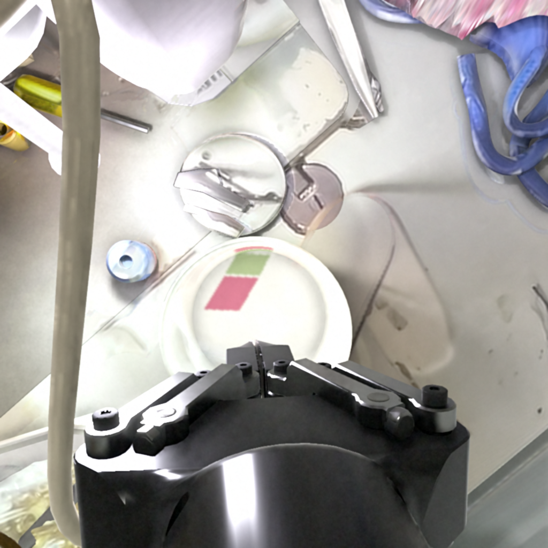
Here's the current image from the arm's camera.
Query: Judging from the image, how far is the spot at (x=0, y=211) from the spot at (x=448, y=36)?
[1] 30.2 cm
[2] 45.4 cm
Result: [1] 30.2 cm
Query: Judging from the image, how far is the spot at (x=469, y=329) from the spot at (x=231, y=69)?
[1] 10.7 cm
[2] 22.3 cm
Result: [2] 22.3 cm
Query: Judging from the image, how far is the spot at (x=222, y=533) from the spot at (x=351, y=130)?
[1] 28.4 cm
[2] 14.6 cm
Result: [1] 28.4 cm
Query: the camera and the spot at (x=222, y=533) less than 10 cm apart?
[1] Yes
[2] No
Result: [1] Yes
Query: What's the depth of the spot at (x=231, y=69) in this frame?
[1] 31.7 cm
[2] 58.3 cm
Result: [1] 31.7 cm
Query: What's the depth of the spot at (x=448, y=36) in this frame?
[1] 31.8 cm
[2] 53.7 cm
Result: [1] 31.8 cm
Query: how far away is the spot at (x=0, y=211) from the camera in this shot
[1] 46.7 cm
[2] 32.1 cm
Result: [2] 32.1 cm
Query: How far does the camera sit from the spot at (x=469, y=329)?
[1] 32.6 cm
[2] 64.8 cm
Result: [1] 32.6 cm
